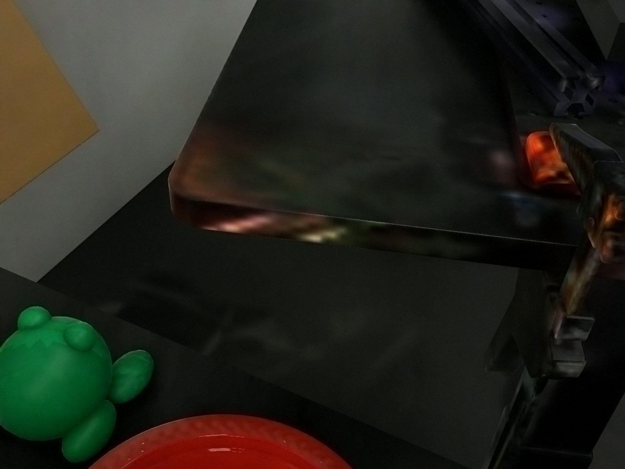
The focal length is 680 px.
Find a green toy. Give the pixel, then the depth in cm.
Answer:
[61,360], 39.7 cm

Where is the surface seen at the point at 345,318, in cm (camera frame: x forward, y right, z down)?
(152.3, 7.4, 18.6)

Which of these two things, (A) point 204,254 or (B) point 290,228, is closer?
(B) point 290,228

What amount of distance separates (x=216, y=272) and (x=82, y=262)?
31.6 centimetres

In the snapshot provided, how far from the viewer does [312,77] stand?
0.45 meters

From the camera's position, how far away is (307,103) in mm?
425

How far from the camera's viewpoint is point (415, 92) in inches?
17.42

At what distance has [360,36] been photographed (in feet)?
1.65

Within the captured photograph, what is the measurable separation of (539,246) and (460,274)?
4.415 feet

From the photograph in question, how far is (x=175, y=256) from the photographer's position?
1.64 m

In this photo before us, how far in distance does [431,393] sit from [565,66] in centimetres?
107.4

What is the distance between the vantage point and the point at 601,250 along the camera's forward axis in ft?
0.96

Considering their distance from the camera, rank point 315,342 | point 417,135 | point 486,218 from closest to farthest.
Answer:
1. point 486,218
2. point 417,135
3. point 315,342

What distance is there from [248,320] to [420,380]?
1.277 ft

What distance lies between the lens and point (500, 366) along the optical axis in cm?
45.1

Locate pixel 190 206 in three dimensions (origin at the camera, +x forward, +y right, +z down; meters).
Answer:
(0.349, -0.062, -0.014)

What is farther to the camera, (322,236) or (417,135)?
(417,135)

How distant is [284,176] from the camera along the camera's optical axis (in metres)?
0.36
